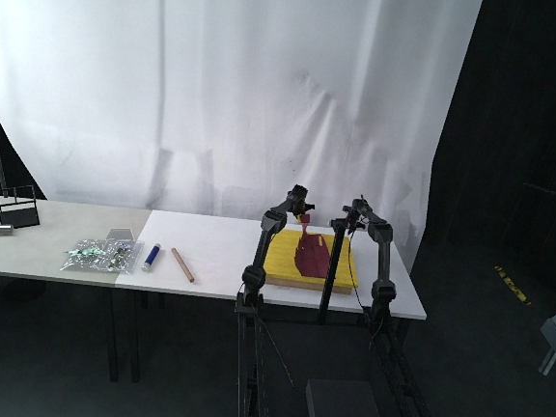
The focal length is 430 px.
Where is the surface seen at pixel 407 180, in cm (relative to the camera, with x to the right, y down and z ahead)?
(78.6, -16.7, 270.5)

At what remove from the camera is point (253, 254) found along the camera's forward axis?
2.394 m

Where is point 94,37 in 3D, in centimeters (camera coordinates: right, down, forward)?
(-100.4, -93.6, 229.4)

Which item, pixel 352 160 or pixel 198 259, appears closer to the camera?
pixel 198 259

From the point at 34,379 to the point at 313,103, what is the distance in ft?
7.298

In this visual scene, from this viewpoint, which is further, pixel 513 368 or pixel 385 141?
pixel 513 368

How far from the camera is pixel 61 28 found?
2.270 metres

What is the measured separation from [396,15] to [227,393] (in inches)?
88.03

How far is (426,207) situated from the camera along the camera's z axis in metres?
2.802

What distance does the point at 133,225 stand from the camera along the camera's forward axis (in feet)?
8.226

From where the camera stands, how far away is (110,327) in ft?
7.269

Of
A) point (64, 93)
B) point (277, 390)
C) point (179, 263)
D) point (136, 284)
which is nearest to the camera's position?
point (277, 390)

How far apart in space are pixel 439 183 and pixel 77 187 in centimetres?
300.0

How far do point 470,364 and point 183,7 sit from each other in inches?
109.96

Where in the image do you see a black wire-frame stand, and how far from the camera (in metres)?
[30, 215], 2.430 metres

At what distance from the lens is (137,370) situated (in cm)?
237.8

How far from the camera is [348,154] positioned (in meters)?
2.620

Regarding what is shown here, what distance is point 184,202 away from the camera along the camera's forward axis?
109.43 inches
